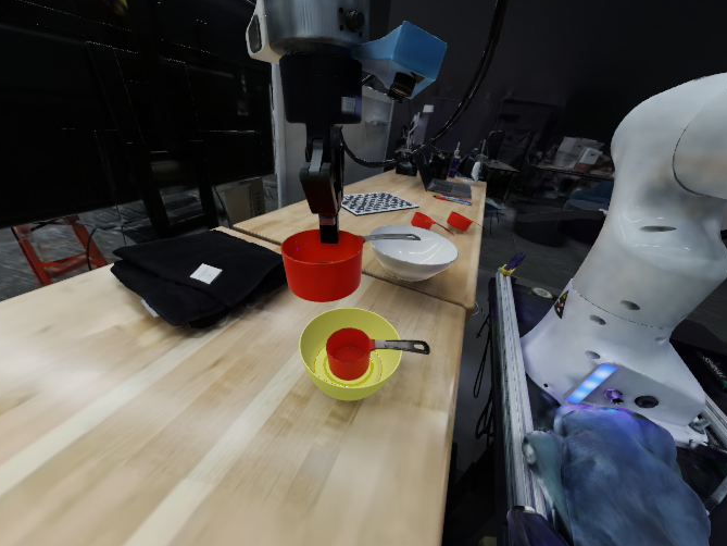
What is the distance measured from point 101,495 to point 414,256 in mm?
515

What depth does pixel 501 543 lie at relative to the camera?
0.239 meters

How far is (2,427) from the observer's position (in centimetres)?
22.5

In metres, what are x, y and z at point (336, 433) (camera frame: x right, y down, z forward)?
(-0.027, 0.160, 0.251)

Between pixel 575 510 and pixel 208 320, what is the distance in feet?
1.454

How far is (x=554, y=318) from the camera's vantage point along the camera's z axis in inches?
14.17

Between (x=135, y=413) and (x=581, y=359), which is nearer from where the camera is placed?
(x=135, y=413)

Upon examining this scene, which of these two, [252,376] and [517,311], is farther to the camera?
[517,311]

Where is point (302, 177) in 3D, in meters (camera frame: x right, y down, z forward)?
(-0.053, -0.084, 0.213)

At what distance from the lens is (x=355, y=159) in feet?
1.295

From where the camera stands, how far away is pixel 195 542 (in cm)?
18.2

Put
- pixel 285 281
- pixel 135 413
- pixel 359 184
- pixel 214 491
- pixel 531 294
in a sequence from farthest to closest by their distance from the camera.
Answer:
pixel 359 184, pixel 531 294, pixel 285 281, pixel 135 413, pixel 214 491

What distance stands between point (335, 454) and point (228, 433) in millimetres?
104

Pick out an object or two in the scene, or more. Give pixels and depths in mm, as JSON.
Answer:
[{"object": "small red pot", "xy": [341, 349], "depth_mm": 323}, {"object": "grey laptop", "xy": [441, 186], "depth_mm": 1267}, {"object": "black folded cloth", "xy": [183, 280], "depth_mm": 367}]

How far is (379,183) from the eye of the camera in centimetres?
123.4

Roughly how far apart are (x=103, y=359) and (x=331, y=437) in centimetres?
27.9

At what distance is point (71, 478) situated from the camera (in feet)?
0.665

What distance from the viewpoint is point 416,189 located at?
3.961 ft
